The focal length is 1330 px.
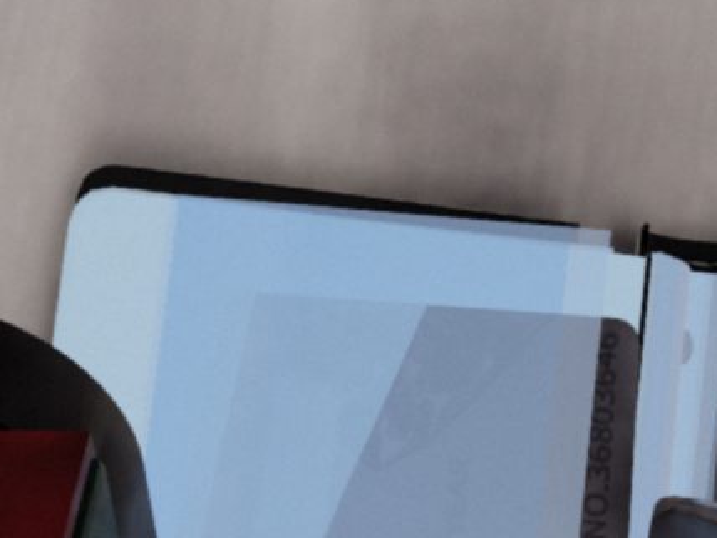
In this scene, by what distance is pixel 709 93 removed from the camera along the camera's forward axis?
17.7 centimetres

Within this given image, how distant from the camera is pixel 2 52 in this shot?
0.17m

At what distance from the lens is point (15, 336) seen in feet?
0.10

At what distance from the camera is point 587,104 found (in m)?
0.17

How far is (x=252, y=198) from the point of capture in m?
0.17

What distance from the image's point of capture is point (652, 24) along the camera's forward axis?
6.98 inches

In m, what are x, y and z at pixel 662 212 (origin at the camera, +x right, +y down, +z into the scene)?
(0.040, -0.008, 0.175)

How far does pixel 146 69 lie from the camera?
171mm

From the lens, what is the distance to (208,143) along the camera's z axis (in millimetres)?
170

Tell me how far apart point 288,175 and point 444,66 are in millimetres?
25

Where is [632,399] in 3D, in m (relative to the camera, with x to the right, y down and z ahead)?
(0.032, 0.015, 0.156)

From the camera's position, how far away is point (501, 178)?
0.569 feet

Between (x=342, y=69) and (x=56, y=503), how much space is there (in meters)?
0.15

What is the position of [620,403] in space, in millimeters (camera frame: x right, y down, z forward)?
(31, 16, 156)
